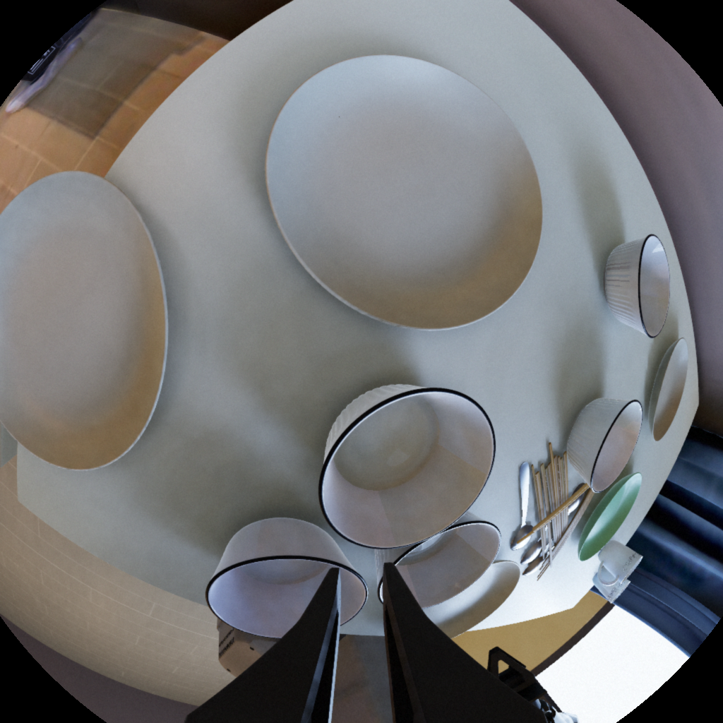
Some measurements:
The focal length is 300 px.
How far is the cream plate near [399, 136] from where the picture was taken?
0.166 m
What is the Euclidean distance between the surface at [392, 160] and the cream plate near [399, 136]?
0.022 m
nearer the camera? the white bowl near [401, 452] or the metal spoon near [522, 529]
the white bowl
